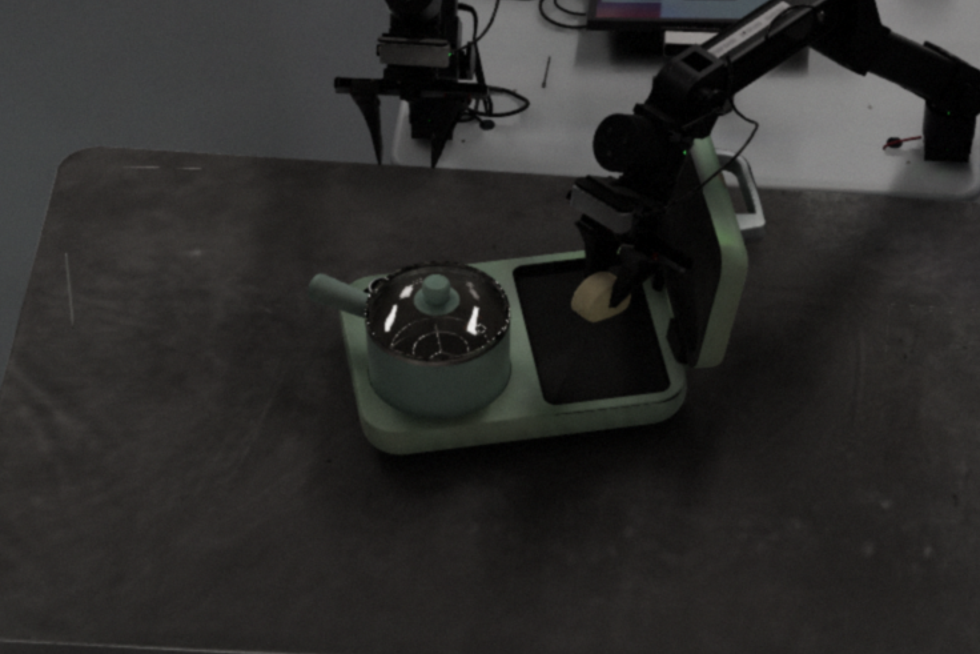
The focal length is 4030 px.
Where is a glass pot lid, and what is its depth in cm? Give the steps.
Position in the image: (469, 303)
Edges: (364, 311), (509, 311)
Apparent size = 509 - 364 = 145 px
Actual size ~ 15.7 cm
Distance from the camera = focal length * actual size / apparent size = 4030 * 15.7 / 145 = 436.4 cm
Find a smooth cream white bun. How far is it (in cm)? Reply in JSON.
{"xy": [595, 295], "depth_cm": 431.1}
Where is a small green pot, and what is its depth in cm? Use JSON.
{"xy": [480, 378], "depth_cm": 433.4}
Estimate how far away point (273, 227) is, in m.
4.680
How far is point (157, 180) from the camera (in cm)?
474.6
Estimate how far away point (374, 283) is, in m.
4.492
